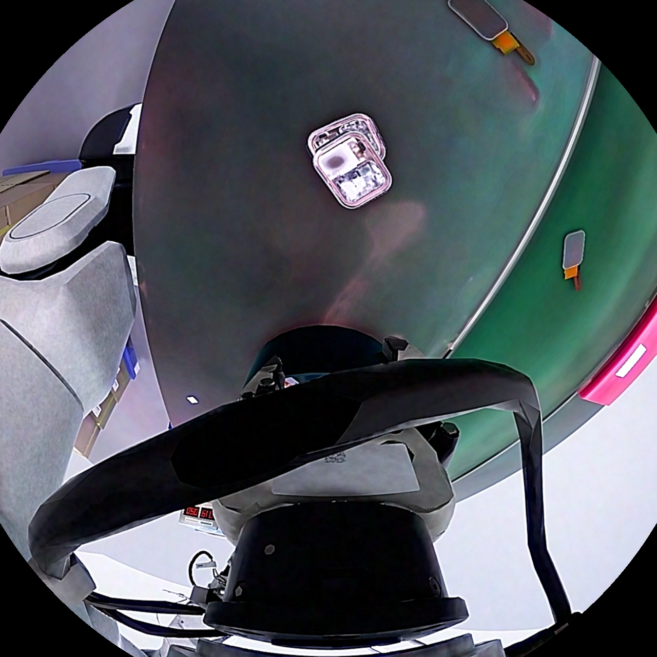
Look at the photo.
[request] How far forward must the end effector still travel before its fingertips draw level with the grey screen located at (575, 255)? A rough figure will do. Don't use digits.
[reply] Five centimetres
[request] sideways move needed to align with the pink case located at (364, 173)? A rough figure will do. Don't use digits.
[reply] Two centimetres right
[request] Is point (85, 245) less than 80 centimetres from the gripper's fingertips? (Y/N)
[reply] Y
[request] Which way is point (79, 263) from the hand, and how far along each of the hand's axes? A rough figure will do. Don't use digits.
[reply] Twenty-seven centimetres left, then nine centimetres up, then four centimetres forward
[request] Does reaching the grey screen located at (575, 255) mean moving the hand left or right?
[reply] Right
